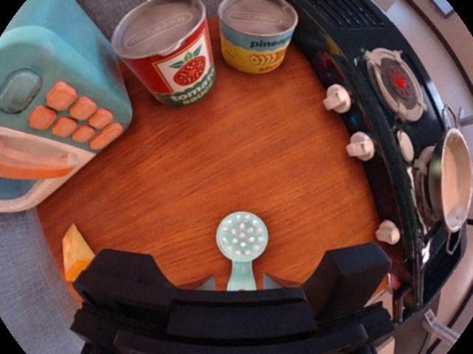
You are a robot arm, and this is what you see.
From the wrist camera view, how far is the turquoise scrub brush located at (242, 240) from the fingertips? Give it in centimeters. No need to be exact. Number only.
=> 3
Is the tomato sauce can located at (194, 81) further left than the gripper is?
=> yes
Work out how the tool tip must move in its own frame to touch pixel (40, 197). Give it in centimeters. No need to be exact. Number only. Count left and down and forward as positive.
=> 24, -6, 2
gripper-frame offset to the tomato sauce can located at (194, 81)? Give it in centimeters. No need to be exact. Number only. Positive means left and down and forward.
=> 3, -15, 4
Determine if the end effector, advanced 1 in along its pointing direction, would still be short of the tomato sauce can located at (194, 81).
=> yes
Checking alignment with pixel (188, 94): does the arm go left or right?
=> left
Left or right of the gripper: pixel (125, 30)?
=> left
